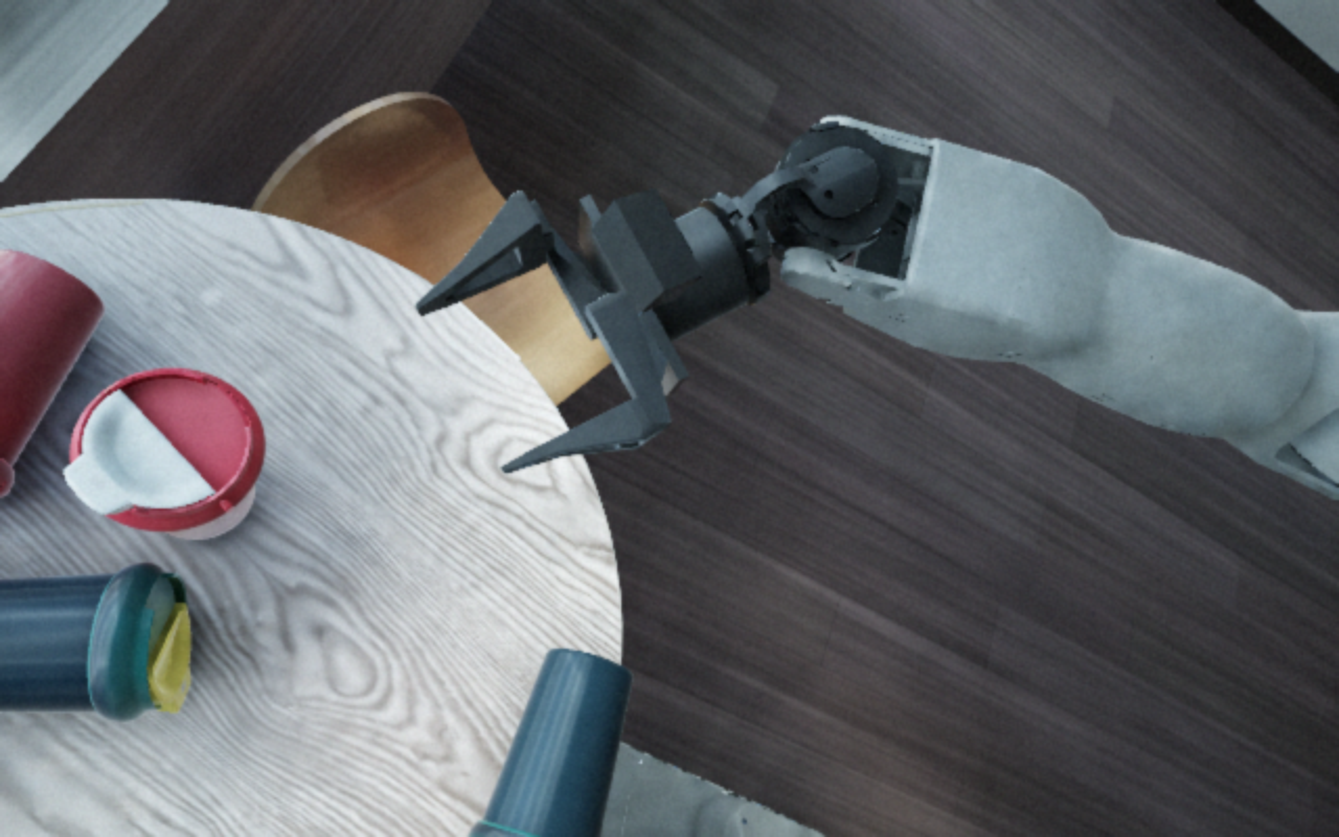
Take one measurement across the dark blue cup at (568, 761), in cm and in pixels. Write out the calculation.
Real size ≈ 7.0 cm
Edge pixels: (513, 737), (612, 780)
Size in pixels = √((612 − 513)² + (780 − 737)²) = 108 px
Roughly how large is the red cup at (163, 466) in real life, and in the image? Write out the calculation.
Real size ≈ 8.4 cm
Edge pixels: (147, 531), (188, 368)
Size in pixels = √((188 − 147)² + (531 − 368)²) = 168 px
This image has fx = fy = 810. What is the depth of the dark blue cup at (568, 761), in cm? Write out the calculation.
Depth = focal length × real size / size in pixels = 810 × 7.0 / 108 = 52.5 cm
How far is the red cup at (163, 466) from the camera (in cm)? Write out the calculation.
Depth = focal length × real size / size in pixels = 810 × 8.4 / 168 = 40.5 cm
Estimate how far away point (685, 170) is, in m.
2.083
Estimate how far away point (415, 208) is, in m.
1.079
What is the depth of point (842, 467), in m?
2.035
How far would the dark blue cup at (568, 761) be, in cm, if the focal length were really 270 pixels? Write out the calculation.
Depth = focal length × real size / size in pixels = 270 × 7.0 / 108 = 17.5 cm
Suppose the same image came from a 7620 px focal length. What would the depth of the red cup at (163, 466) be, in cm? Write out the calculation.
Depth = focal length × real size / size in pixels = 7620 × 8.4 / 168 = 381.0 cm
